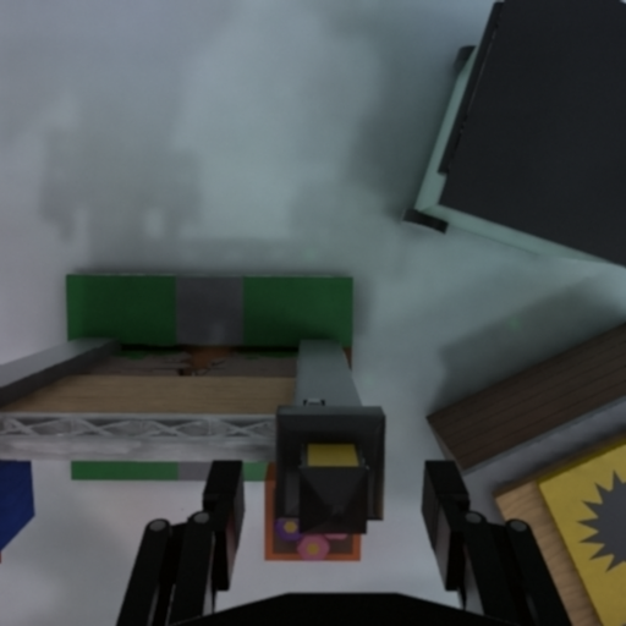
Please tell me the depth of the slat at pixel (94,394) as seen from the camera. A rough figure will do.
~10 inches
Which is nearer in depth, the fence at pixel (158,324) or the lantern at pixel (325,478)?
The lantern
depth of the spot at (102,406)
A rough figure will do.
~9 inches
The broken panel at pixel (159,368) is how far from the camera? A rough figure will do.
~13 inches
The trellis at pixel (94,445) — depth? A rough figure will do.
~8 inches
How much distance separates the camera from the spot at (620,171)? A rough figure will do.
~10 inches
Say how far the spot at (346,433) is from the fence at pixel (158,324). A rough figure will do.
~9 inches
